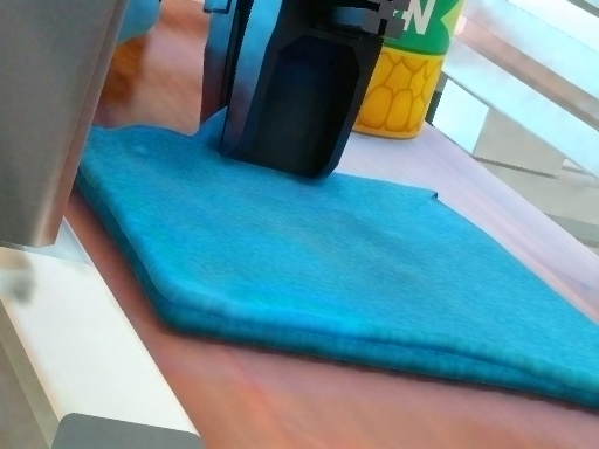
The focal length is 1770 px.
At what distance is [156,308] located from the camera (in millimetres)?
313

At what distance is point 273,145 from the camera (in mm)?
413

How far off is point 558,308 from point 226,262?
84mm

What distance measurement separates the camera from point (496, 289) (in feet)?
1.238

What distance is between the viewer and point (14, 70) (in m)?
0.189

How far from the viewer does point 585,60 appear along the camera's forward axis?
0.584 metres

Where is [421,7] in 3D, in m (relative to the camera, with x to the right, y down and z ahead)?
(0.035, -0.063, 0.509)

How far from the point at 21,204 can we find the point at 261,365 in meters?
0.120

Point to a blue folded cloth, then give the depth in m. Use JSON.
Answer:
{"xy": [208, 212], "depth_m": 0.362}

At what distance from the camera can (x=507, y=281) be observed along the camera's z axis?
0.387m

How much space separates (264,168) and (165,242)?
0.271 feet

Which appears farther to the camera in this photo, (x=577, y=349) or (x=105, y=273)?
(x=577, y=349)

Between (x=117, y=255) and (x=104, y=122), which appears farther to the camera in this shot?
(x=104, y=122)

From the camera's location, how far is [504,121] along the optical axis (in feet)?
2.096

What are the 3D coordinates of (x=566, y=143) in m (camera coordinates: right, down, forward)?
(0.089, -0.027, 0.585)

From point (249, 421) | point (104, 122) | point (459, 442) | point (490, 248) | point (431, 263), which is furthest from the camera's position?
point (104, 122)

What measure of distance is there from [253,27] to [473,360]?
10.9cm

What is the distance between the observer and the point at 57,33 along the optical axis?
18.9cm
